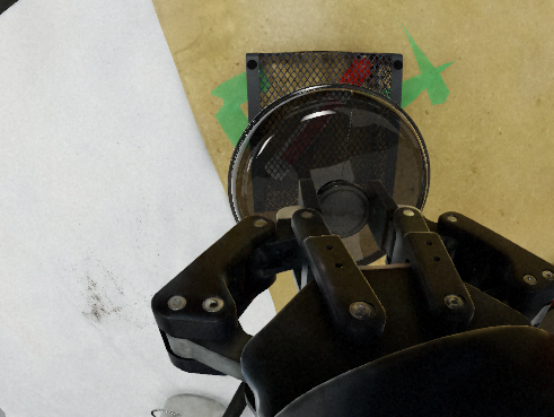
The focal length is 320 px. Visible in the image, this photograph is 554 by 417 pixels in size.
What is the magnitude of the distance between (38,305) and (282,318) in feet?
1.560

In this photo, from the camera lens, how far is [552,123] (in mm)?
251

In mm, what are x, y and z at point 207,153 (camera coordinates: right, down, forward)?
(-60, -47, 272)

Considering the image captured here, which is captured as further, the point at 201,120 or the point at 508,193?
the point at 508,193

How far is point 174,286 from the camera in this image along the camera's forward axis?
0.087m

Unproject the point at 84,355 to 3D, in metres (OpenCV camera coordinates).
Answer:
(-0.308, 0.241, 0.422)

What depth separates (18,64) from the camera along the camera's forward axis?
0.228 m

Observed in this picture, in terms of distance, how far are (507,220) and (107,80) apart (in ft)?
1.425

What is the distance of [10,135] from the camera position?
26.1cm

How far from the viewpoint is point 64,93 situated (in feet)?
0.802

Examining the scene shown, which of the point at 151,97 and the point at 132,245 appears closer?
the point at 151,97

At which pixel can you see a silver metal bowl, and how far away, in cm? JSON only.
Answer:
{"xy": [198, 416], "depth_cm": 40.3}

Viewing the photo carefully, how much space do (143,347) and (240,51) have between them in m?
0.390

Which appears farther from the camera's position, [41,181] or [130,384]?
[130,384]

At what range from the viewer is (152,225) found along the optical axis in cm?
30.6

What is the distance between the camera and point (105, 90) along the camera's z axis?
0.245 m

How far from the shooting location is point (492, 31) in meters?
0.215

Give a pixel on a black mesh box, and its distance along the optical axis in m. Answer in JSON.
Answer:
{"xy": [254, 74], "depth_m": 0.186}

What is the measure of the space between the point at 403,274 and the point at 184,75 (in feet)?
0.746
